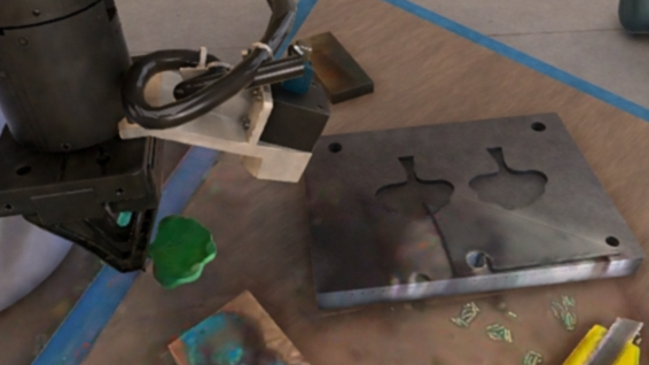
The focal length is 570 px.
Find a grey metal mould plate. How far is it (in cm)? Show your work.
Pixel: (459, 185)
Edges: (308, 224), (606, 190)
Size in the image = √((606 - 308)² + (224 - 190)²) = 300 px
True size ≈ 20.0 cm
Distance from the camera = focal length × true size / size in the image = 570 × 20.0 / 300 = 38.0 cm
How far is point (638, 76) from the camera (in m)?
0.58
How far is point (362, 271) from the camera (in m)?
0.34
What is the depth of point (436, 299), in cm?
34.6
